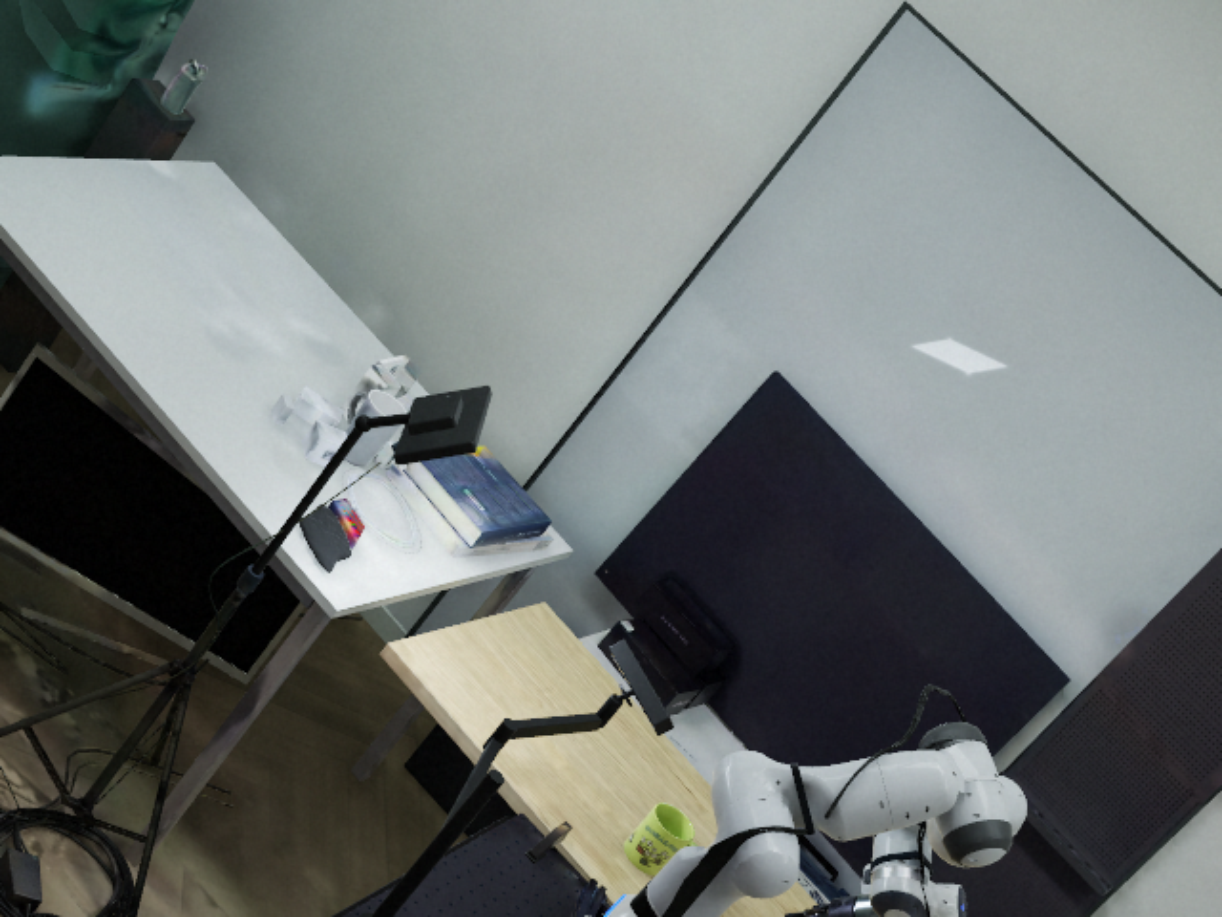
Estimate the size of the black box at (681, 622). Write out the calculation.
Real size ~ 21.3 cm
Edge pixels: (648, 588), (719, 662)
Size in pixels = sqrt((719 - 648)**2 + (662 - 588)**2) = 103 px
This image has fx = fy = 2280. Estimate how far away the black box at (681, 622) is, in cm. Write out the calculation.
Depth = focal length * real size / size in pixels = 2280 * 21.3 / 103 = 471.5 cm
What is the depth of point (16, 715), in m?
4.338
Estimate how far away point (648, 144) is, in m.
4.852
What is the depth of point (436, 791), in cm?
494.1
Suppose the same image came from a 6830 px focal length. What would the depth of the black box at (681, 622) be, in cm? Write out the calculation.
Depth = focal length * real size / size in pixels = 6830 * 21.3 / 103 = 1412.4 cm
